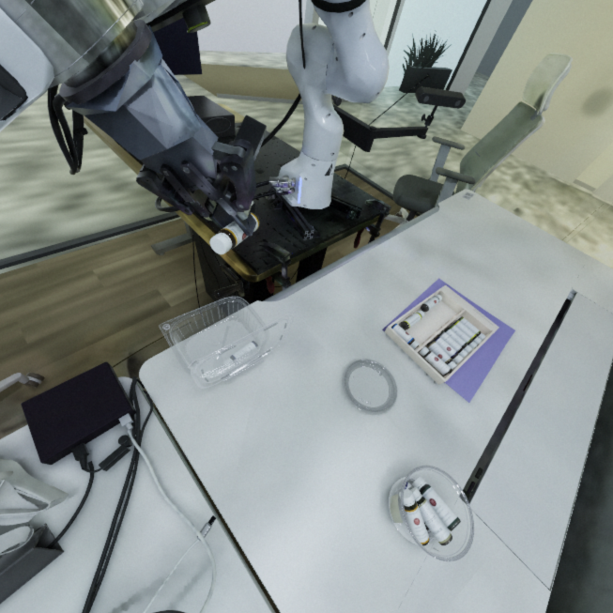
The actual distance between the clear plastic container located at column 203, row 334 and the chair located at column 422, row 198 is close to 181 cm.
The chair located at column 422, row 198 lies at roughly 183 cm from the camera.
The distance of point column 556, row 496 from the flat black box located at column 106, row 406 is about 87 cm.
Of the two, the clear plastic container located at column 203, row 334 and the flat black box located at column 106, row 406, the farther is the clear plastic container.
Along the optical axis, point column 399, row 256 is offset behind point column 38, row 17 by 76 cm.
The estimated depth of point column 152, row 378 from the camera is 50 cm.
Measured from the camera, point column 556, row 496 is 49 cm away.
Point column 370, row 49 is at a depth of 58 cm.
